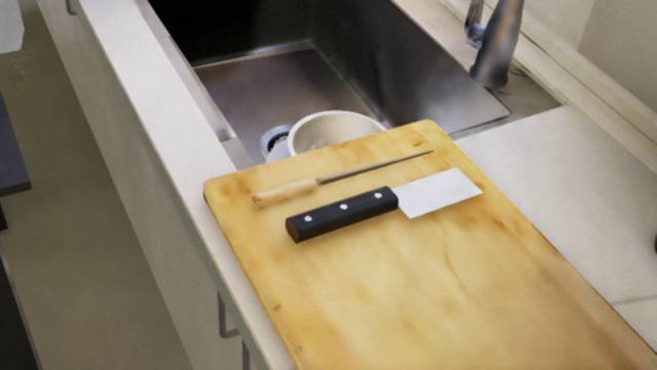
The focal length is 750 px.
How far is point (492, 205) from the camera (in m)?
0.80
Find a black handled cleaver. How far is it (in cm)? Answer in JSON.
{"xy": [421, 204], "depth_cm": 78.0}
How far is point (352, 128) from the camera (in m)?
1.12
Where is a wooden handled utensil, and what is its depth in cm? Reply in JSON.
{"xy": [285, 191], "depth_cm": 77.9}
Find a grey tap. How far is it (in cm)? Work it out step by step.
Position in the image: (503, 23)
Opposite edges: (482, 37), (516, 46)
Span in pixels = √((516 - 482)² + (46 - 37)²) = 35 px
Actual span ≈ 4.5 cm
Distance from the camera = focal length · actual span / span in pixels = 750 · 4.5 / 35 = 96.4 cm
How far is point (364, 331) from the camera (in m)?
0.67
